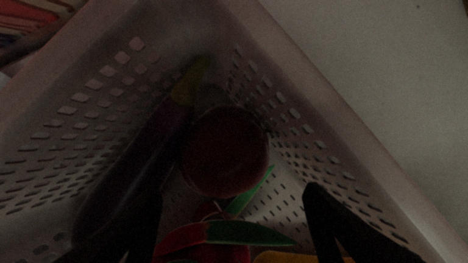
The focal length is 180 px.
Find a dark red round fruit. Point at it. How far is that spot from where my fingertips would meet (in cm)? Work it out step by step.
Where the fingertips would meet: pixel (233, 193), depth ~ 10.0 cm
Dark red round fruit: pixel (217, 168), depth ~ 11.6 cm
Ahead = object depth - fingertip depth = 11.6 - 10.0 = 1.6 cm
Right of the fingertips ~ -1.0 cm
Down from the fingertips ~ -1.1 cm
Distance = sqrt(ahead**2 + right**2 + down**2) = sqrt(1.6**2 + (-1.0)**2 + (-1.1)**2) = 2.2 cm
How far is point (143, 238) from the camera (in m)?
0.09
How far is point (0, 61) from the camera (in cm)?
21.2
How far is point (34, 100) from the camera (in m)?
0.08
